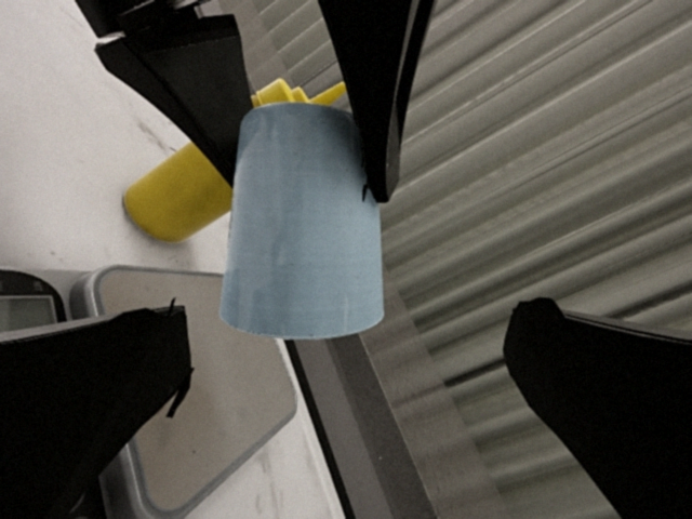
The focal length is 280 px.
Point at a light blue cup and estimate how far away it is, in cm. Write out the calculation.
Location: (290, 212)
Edge pixels: (301, 101), (301, 339)
Apparent size = 339 − 101 = 238 px
True size ≈ 8.1 cm
Depth = focal length × true size ÷ apparent size = 280 × 8.1 ÷ 238 = 9.5 cm
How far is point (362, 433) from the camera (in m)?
0.310
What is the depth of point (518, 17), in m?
0.961
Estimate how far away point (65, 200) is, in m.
0.192
